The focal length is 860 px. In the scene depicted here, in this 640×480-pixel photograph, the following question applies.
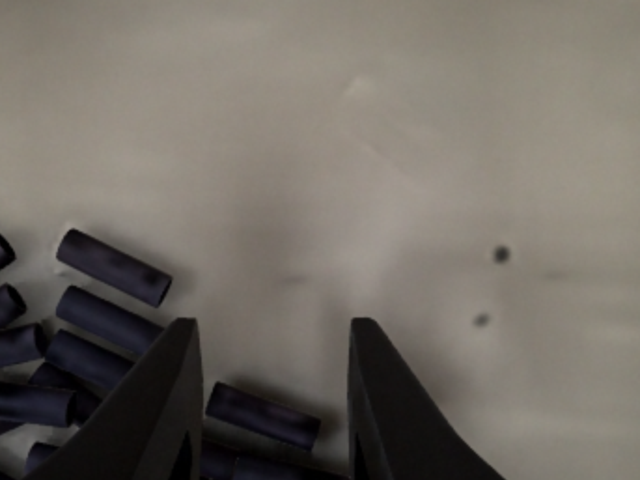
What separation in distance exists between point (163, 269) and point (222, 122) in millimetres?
30

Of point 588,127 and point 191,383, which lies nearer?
point 191,383

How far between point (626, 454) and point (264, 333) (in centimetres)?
7.1

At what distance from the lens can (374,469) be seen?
0.284 feet

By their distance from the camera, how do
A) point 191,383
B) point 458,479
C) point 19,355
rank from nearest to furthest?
point 458,479 → point 191,383 → point 19,355

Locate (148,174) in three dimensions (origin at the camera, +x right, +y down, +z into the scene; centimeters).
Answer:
(-3.2, -1.2, 16.1)

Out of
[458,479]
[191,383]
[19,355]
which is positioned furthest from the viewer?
[19,355]

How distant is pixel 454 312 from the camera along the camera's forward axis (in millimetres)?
161

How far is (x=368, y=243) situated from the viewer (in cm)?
16.1

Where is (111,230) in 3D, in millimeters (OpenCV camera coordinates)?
(-39, -2, 160)

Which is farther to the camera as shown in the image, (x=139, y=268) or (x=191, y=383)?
(x=139, y=268)

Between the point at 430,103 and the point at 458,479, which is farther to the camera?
the point at 430,103

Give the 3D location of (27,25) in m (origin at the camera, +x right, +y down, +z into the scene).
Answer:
(-0.055, -0.040, 0.161)

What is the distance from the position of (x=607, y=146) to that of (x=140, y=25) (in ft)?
0.295

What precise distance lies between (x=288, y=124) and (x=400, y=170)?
2.3 centimetres

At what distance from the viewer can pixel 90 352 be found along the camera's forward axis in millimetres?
152

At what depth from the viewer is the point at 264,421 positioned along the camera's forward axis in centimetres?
15.2

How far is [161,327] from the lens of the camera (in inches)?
6.09

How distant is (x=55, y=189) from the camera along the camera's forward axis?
0.160 metres

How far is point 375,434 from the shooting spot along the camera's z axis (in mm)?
84

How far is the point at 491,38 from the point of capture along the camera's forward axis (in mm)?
163

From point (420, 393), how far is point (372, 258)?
0.236 ft
